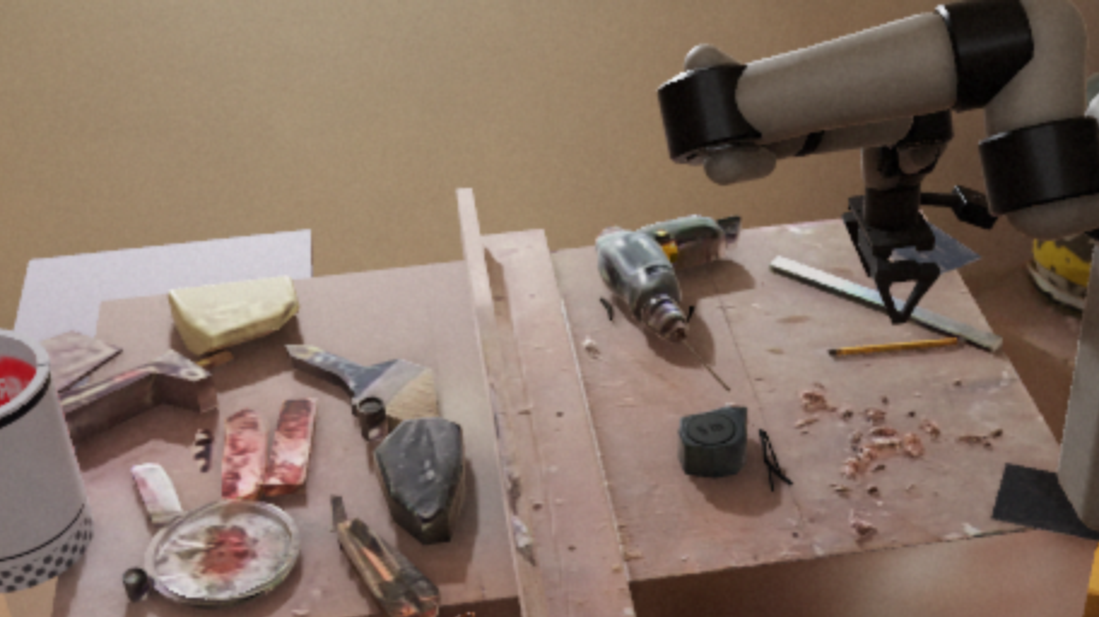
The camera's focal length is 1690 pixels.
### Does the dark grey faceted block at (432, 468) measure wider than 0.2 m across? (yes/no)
no

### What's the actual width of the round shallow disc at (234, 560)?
Around 0.15 m across.

